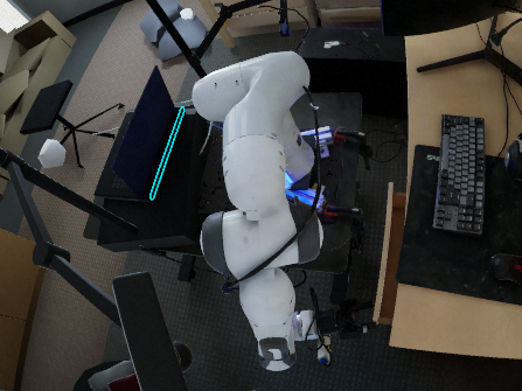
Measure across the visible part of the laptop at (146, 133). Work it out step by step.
Actual size ≈ 40.2 cm
Edge pixels: (122, 199), (165, 84)
Size in pixels = √((165 - 122)² + (199 - 84)²) = 123 px
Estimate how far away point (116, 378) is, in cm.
167.0
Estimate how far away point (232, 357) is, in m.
1.690
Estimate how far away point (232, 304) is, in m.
1.790
